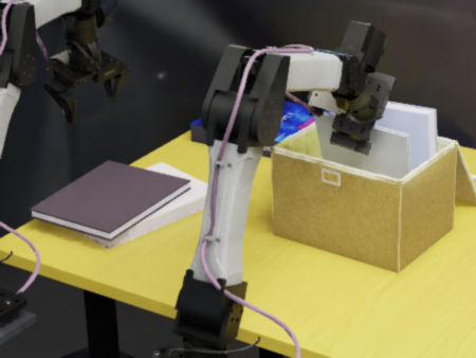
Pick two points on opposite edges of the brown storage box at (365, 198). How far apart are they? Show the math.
Physical size: about 32.0 cm
Edges: (272, 187), (454, 209)
Size in pixels = sqrt((454 - 272)^2 + (209 - 187)^2) = 183 px
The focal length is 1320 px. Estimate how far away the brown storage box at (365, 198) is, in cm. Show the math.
Distance from the camera = focal length * physical size / size in pixels = 1320 * 32.0 / 183 = 230.8 cm
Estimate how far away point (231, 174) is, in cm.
177.1
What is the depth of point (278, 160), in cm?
223.4
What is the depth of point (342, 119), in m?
2.136
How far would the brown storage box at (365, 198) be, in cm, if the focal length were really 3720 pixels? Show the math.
Distance from the camera = focal length * physical size / size in pixels = 3720 * 32.0 / 183 = 650.5 cm
